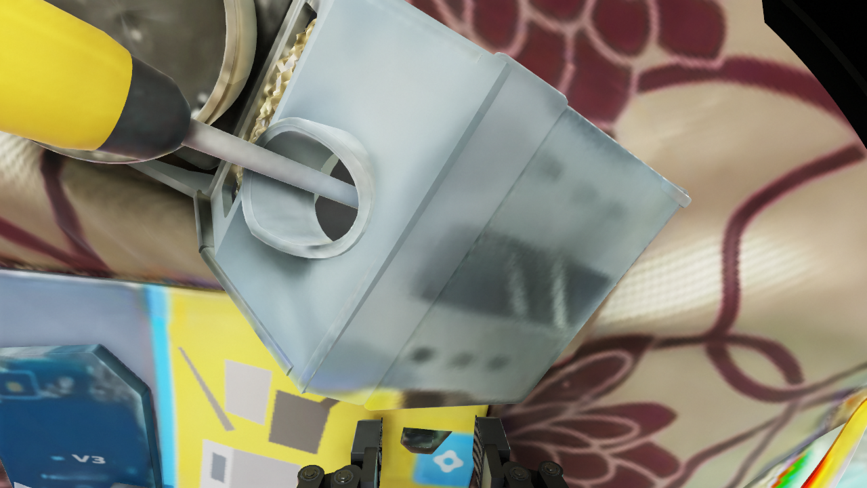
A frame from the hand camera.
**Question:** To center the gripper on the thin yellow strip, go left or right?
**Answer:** Right.

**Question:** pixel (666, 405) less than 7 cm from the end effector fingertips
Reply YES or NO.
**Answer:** NO.

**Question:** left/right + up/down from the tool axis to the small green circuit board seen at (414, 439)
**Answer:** Left by 0.5 cm, down by 1.2 cm.

